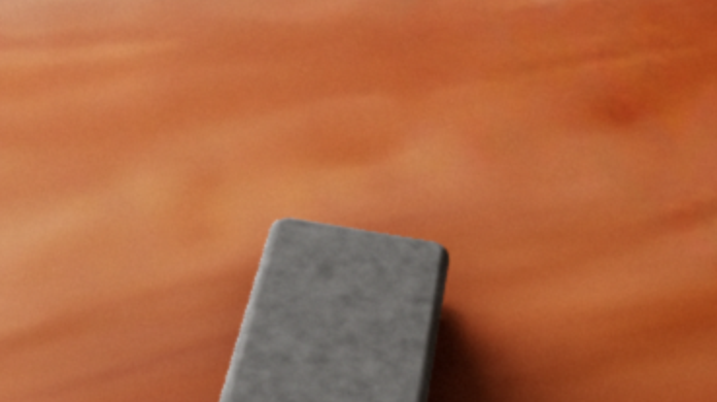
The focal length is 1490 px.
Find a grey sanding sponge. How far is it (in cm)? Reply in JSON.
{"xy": [348, 290], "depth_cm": 22.0}
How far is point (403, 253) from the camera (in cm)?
22.6
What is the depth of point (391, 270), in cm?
22.3
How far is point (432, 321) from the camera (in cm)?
21.6
